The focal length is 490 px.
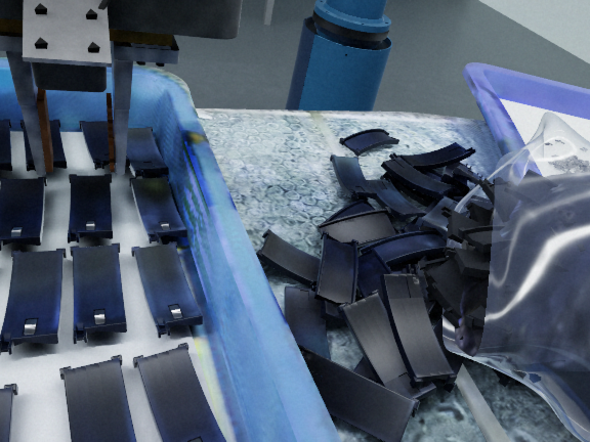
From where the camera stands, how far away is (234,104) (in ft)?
6.577

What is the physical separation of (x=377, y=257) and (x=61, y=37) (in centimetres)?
17.6

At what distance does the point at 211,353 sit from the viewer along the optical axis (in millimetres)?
211

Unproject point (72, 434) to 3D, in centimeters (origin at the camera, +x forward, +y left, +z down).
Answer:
(16.9, 7.4, 7.1)

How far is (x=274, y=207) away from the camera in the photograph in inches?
12.20

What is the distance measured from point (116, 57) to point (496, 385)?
8.96 inches

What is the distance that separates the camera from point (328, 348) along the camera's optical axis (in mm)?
223

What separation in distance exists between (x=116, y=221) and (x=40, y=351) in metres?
0.083

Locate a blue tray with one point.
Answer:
(481, 85)

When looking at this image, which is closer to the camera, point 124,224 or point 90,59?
point 90,59

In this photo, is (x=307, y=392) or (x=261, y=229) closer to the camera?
(x=307, y=392)

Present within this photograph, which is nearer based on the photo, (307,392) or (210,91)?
(307,392)

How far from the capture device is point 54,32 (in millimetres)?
175

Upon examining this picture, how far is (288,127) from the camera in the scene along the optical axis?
396 mm

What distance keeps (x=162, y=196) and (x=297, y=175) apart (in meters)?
0.102

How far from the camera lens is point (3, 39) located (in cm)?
19.6

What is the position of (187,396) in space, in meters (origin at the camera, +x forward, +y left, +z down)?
(0.187, 0.040, 0.066)

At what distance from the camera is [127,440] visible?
0.558 ft
